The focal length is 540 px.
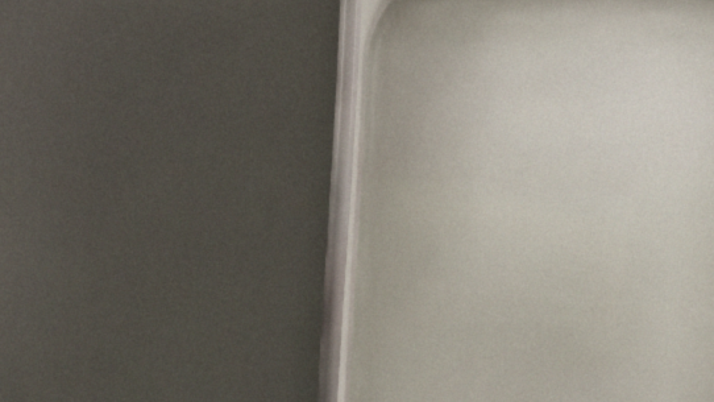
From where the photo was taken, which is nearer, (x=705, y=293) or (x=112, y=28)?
(x=112, y=28)

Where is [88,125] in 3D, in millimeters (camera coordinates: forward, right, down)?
(168, -84, -23)

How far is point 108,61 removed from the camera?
16.7cm

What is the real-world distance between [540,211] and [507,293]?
29mm

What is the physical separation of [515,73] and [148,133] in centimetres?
11.9

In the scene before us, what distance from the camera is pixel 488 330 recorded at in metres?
0.183

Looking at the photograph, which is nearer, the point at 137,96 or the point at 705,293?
the point at 137,96

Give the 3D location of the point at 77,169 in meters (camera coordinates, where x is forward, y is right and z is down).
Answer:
(0.169, -0.088, -0.010)

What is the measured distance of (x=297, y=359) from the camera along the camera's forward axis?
7.18 inches

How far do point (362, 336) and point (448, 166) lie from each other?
0.062 m

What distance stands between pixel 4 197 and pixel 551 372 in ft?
0.614

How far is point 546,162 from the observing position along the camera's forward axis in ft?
0.586

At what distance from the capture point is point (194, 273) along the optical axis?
17.6cm

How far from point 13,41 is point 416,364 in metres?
0.163

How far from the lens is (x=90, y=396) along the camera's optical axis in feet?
0.582

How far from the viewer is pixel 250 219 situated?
17.6 centimetres

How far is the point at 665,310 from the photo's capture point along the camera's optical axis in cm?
18.9

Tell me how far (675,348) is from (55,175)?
0.705ft

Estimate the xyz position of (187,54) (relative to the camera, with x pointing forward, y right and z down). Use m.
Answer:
(0.169, -0.053, -0.046)

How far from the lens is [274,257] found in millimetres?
178
